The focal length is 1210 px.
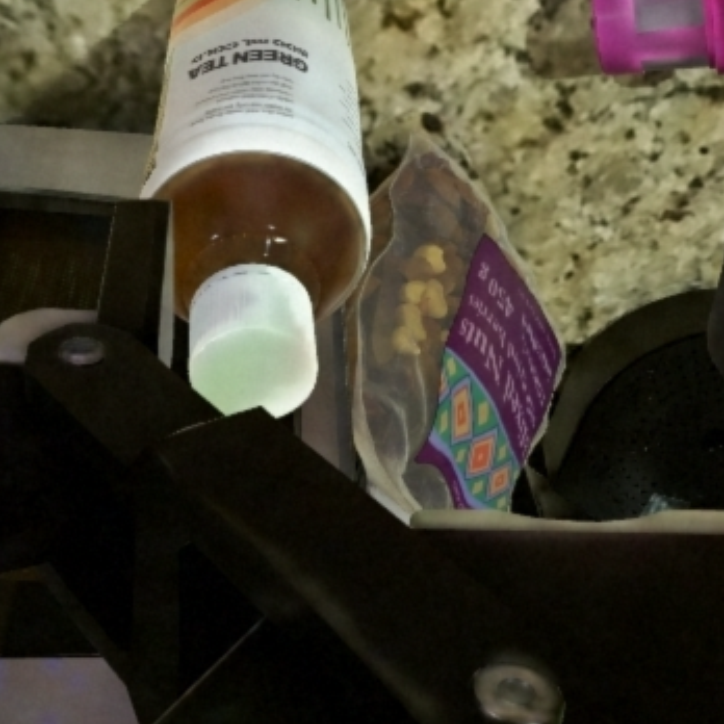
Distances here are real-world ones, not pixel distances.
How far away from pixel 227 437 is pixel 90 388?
1.9cm

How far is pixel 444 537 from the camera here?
0.101 meters

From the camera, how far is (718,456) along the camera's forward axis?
549 mm

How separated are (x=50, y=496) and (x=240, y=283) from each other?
0.560ft

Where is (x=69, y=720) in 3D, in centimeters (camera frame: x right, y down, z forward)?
(-5.8, 7.1, 24.2)

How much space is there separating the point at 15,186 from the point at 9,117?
0.078 metres

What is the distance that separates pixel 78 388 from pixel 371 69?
0.365 meters

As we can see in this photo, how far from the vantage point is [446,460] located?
0.414 meters

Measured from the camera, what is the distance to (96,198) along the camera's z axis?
395 millimetres

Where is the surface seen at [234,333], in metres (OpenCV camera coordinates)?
(-0.029, -0.006, 0.270)

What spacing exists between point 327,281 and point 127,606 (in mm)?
201

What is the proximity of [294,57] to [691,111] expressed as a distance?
197mm

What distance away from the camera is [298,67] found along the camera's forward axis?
342mm

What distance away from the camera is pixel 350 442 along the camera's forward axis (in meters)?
0.322

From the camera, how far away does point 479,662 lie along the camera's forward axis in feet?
0.264

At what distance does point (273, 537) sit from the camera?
8.8 cm

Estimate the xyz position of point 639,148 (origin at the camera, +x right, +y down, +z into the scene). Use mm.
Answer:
(109, -85, 486)

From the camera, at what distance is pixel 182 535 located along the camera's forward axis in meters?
0.095
